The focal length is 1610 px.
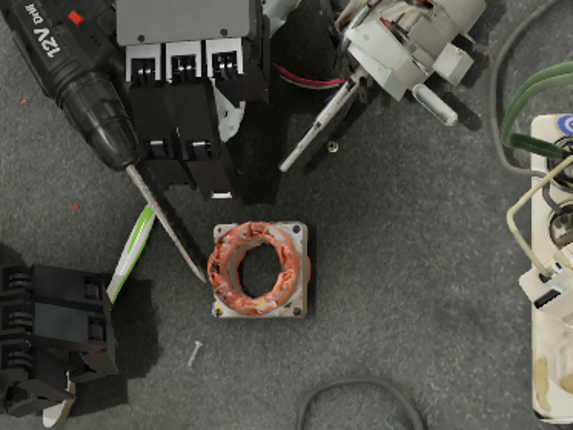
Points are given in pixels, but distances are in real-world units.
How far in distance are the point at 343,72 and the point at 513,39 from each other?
128 mm

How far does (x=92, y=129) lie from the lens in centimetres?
124.2

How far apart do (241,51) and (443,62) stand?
15.7cm

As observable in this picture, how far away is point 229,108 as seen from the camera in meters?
1.25

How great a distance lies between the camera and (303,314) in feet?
3.91

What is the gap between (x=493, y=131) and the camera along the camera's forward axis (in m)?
1.17

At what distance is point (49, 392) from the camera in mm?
1134

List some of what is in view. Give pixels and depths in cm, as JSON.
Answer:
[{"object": "black cordless drill", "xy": [79, 59], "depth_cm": 125.3}]

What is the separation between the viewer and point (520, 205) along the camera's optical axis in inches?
41.25

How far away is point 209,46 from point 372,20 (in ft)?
0.41

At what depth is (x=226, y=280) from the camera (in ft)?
3.94

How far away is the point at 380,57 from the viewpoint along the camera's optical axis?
1.14 m

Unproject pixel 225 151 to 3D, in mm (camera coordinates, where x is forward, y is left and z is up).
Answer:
(1139, 43, 45)

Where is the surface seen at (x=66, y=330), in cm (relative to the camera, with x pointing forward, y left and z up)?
(112.7, 15.4, -8.2)
